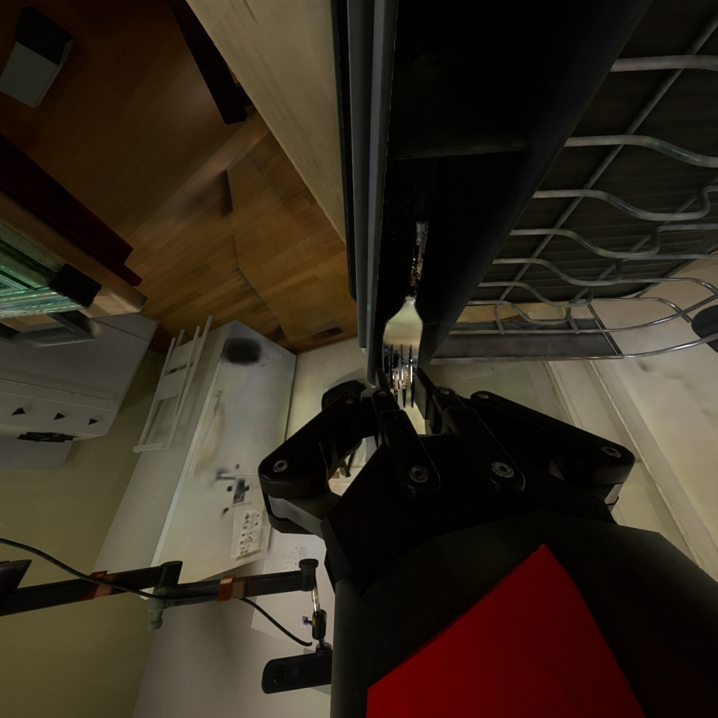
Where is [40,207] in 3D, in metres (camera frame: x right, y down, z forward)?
(-0.378, -0.180, 0.271)

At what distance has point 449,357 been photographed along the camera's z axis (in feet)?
0.895

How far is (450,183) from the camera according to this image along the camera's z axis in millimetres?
118

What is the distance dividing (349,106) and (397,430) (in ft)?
0.591

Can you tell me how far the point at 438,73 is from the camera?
104 millimetres

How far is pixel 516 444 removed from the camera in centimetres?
10.6

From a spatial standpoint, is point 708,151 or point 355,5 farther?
point 708,151

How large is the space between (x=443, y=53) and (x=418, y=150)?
8.7cm

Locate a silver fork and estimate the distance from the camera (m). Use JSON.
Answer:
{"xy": [394, 328], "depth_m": 0.152}

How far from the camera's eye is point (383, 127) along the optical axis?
57 mm

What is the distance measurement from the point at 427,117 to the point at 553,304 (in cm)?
23.7

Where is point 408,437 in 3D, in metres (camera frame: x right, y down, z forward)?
(0.018, 0.029, 0.084)

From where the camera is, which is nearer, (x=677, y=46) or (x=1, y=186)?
(x=677, y=46)

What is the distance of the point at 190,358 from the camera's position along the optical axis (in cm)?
165.0

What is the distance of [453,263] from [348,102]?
110 mm

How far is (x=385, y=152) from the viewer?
6.2 cm

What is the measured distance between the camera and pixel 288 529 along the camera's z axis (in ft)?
0.267

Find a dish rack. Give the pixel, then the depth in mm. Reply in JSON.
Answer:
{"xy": [583, 337], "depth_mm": 281}

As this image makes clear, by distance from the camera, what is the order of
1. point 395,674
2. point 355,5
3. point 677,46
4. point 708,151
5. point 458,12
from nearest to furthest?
point 395,674 < point 355,5 < point 458,12 < point 677,46 < point 708,151
